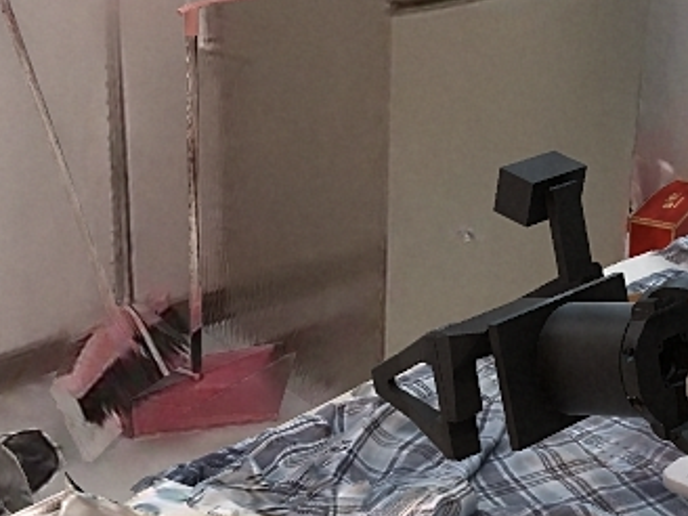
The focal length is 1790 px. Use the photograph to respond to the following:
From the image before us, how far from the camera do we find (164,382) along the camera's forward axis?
2.89 m

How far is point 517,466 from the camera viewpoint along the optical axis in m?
1.41

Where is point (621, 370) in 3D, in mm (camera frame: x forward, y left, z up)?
(845, -132, -53)

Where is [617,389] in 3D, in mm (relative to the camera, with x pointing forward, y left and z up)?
(854, -131, -63)

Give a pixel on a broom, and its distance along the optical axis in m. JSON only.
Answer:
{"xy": [108, 384], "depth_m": 2.877}

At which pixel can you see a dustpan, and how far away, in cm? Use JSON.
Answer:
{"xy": [200, 389], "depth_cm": 287.8}

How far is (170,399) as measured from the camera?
2.86 m

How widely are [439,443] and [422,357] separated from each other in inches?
1.77

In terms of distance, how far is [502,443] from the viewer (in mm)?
1430

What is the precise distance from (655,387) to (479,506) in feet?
1.71

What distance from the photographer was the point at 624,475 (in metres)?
1.39

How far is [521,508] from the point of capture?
51.75 inches

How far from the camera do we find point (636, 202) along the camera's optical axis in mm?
3123

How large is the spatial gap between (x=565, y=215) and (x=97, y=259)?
2.09 meters

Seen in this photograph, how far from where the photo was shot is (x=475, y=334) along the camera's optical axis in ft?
2.89
